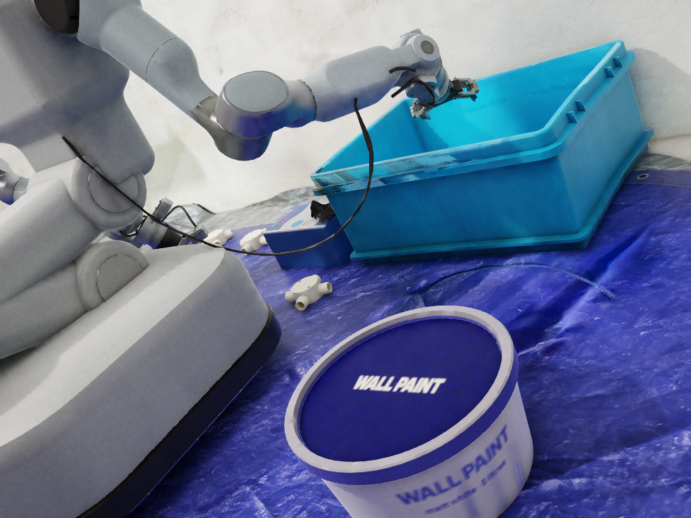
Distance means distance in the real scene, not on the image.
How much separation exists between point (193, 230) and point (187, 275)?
52.4 centimetres

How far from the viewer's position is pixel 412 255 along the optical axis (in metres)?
1.43

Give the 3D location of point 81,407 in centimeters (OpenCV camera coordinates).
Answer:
(-37.6, 21.2, 95.4)

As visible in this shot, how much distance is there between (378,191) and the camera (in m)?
1.37

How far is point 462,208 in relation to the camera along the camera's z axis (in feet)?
4.18

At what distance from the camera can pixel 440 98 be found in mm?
1320

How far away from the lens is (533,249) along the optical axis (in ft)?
4.09

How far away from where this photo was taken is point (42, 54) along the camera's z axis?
1.09 m

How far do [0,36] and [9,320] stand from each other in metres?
0.46

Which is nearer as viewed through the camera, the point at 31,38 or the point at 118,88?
the point at 31,38

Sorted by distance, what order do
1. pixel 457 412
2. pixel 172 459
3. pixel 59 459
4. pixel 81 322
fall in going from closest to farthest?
pixel 457 412
pixel 59 459
pixel 172 459
pixel 81 322

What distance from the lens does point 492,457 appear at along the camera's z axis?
0.74m

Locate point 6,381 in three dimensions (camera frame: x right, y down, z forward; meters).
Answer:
(-0.533, 0.192, 1.053)

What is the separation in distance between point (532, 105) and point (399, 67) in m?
0.53

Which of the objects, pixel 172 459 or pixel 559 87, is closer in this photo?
pixel 172 459

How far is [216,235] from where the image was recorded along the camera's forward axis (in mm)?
2093

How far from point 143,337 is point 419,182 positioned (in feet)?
1.93
